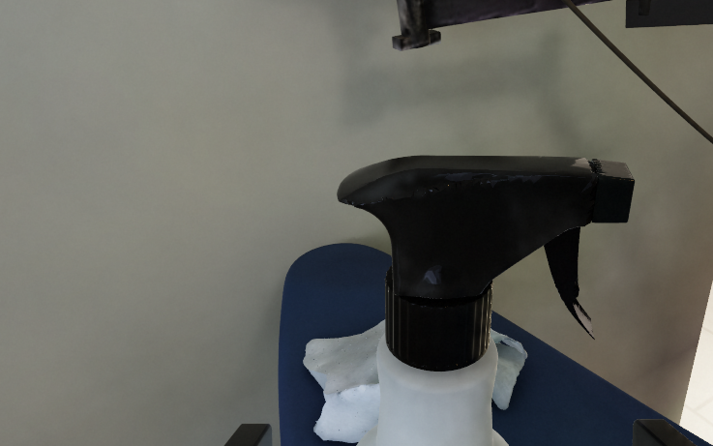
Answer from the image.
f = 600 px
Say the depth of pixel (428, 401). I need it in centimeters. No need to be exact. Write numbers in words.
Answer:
eighteen centimetres
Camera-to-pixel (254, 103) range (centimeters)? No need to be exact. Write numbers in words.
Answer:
fifty-four centimetres
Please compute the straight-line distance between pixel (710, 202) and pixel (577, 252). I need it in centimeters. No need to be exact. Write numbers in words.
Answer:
ninety-three centimetres
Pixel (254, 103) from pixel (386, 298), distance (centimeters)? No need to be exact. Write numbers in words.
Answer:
forty centimetres
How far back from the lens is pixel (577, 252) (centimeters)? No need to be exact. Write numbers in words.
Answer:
sixteen centimetres
